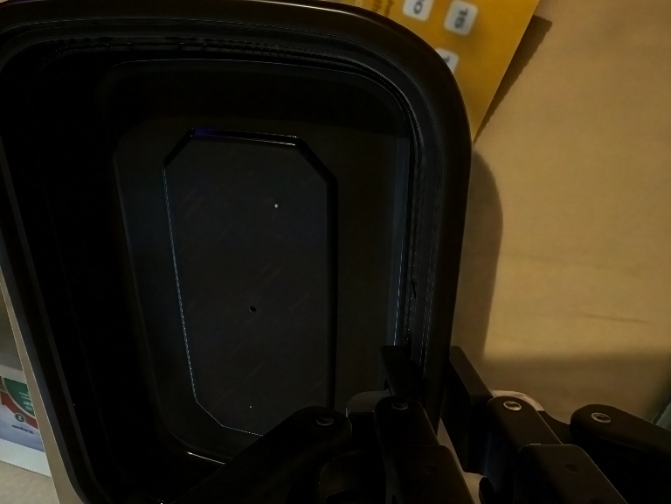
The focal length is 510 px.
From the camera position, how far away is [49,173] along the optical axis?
175 mm

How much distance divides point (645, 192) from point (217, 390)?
0.183 meters

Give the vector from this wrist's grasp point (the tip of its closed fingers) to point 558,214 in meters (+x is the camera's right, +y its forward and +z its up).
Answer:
(0.045, 0.000, 0.051)

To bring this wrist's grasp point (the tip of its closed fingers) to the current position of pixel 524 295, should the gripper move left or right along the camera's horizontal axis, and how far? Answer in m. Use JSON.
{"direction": "right", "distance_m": 0.040}

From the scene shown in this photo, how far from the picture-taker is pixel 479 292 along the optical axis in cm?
18.5

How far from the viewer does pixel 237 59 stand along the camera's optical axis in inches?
6.45

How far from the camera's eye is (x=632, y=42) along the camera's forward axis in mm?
142

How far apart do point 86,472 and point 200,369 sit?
6.6 centimetres

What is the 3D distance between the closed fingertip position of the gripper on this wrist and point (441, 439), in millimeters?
68

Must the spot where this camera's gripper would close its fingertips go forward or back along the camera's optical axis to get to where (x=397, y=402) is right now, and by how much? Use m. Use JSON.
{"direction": "back", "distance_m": 0.046}

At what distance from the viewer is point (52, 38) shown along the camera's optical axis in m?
0.140

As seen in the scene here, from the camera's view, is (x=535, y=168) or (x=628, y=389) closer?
(x=535, y=168)

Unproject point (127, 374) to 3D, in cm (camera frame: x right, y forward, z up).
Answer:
(-9.3, 23.1, -5.5)

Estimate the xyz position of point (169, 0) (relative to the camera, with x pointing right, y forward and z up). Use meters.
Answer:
(-0.040, 0.122, 0.060)

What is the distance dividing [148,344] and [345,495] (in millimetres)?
148

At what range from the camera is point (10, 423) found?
445 mm

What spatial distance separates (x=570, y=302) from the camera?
178mm

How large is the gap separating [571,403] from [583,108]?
110 millimetres

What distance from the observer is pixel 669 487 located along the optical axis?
10.9 cm

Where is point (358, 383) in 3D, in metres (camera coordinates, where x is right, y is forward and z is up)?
(0.009, 0.210, -0.054)

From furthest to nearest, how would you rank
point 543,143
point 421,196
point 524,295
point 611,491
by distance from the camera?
point 524,295 > point 543,143 > point 421,196 > point 611,491

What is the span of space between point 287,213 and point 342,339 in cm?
5.6

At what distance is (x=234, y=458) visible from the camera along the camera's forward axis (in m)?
0.100

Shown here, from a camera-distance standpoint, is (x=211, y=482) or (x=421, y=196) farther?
(x=421, y=196)

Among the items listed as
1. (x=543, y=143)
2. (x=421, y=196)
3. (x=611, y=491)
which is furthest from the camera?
(x=543, y=143)

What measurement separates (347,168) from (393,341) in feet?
0.227
